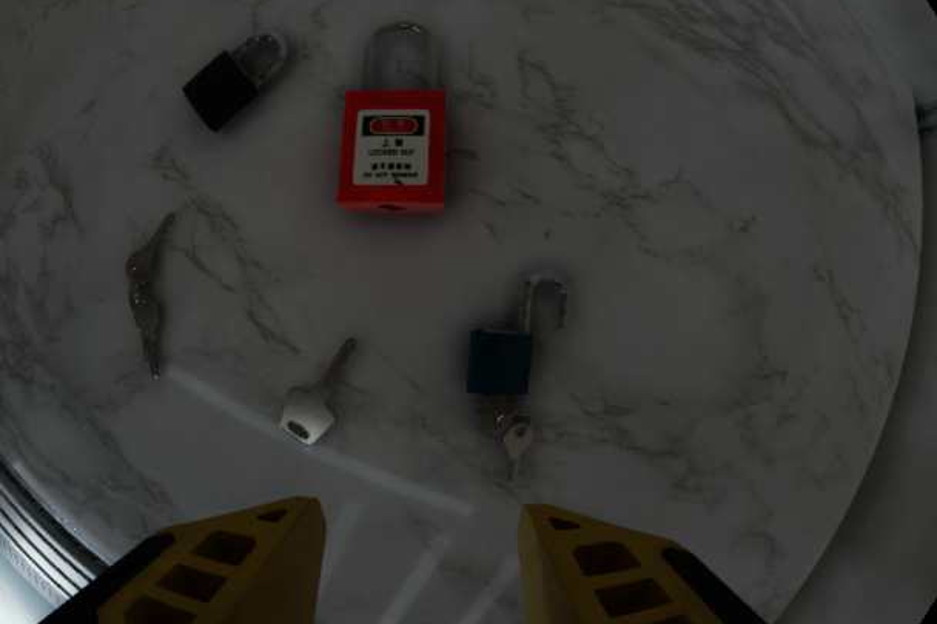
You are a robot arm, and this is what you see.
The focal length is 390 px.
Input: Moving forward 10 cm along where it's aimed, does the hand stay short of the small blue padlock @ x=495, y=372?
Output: no
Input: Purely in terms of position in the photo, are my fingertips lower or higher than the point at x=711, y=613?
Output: The fingertips are higher in the photo.
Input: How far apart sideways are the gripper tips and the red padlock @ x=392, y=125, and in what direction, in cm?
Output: Best guess: 1.3 cm to the left.
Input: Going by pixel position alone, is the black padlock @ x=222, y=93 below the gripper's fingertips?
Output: No.
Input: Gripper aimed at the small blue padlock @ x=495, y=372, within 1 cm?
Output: no
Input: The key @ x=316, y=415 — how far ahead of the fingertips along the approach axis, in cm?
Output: 6.5 cm or so.
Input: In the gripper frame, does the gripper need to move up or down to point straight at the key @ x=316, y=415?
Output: Go down.
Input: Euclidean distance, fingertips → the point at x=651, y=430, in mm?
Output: 131 mm.
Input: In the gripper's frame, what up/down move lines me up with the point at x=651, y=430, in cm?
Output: In the end effector's frame, the vertical correction needed to align with the point at x=651, y=430 is 3.9 cm down.
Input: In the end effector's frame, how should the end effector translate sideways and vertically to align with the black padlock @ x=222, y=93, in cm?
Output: Move 9.1 cm to the left and 11.3 cm up.
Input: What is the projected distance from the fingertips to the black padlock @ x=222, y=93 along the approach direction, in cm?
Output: Around 10.0 cm to go.
